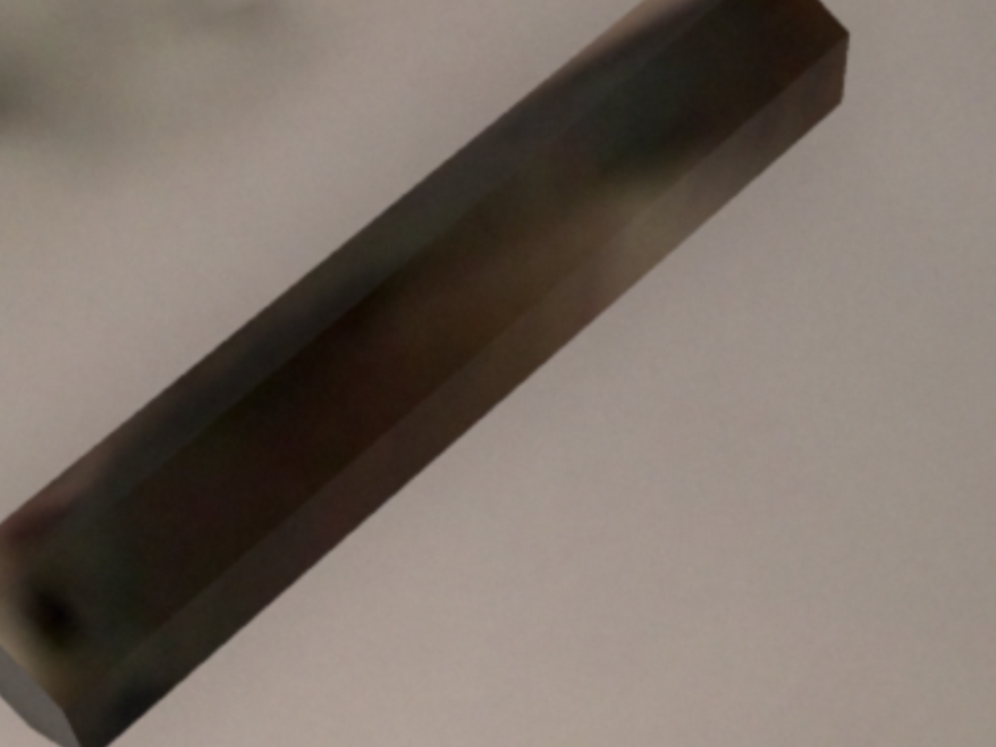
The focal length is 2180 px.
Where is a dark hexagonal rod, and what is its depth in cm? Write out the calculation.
Pixel: (239, 517)
Edge pixels: (329, 257), (475, 424)
Apparent span = √((475 − 329)² + (424 − 257)²) = 222 px
Physical span ≈ 1.5 cm
Distance from the camera = focal length × physical span ÷ apparent span = 2180 × 1.5 ÷ 222 = 14.7 cm
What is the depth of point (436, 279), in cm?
14.3
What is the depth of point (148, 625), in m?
0.13
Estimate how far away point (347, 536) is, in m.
0.14
